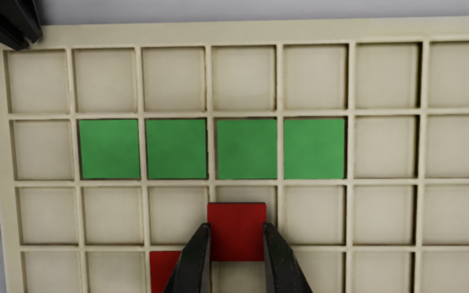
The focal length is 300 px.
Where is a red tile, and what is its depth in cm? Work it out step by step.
Position in the image: (241, 237)
Edges: (236, 202), (236, 261)
Size in the image = 261 - 202 = 59 px
Physical size ≈ 2.5 cm
Distance = focal length × physical size / size in the image = 300 × 2.5 / 59 = 12.7 cm
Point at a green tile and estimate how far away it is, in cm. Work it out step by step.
Position in the image: (247, 155)
Edges: (218, 149), (277, 148)
Size in the image = √((277 - 218)² + (149 - 148)²) = 59 px
Physical size ≈ 2.5 cm
Distance = focal length × physical size / size in the image = 300 × 2.5 / 59 = 12.7 cm
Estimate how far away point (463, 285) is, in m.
0.131
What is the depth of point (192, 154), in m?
0.126
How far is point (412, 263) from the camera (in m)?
0.130
